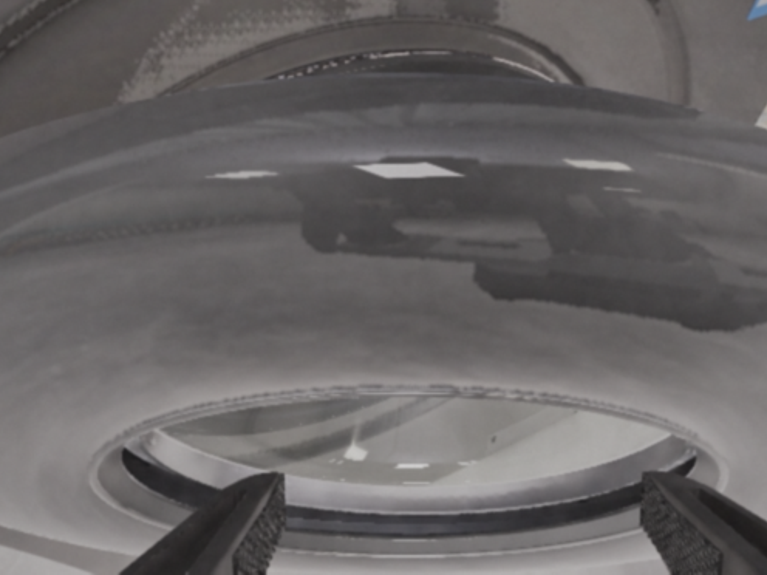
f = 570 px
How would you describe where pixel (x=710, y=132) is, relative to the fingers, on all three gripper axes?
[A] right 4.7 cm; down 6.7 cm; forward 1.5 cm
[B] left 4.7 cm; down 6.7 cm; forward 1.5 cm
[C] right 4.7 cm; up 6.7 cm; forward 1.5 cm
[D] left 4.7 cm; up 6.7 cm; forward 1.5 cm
C
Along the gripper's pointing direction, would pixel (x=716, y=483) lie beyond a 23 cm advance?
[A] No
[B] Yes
A
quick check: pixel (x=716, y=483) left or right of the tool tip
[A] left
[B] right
B
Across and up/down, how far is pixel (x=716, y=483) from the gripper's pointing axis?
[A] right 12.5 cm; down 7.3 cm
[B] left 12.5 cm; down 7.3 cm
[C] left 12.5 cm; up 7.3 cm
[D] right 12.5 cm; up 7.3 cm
A
